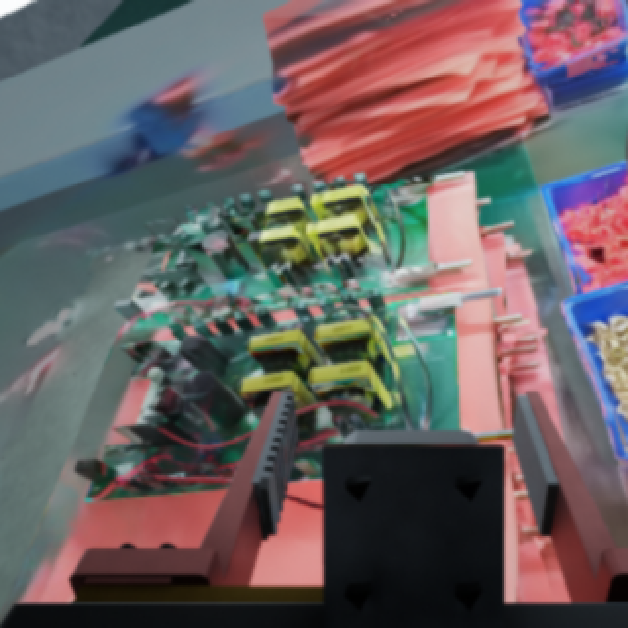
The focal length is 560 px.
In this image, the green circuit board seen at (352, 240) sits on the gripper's left.
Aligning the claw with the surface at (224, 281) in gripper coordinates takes 15 cm to the left and 7 cm down.
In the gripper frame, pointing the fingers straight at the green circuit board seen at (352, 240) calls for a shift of 4 cm to the left and 3 cm down.
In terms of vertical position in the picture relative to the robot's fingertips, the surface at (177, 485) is further down.
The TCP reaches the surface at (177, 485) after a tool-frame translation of 15 cm to the left, 15 cm down and 13 cm forward.
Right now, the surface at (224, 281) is 34 cm from the gripper tips.
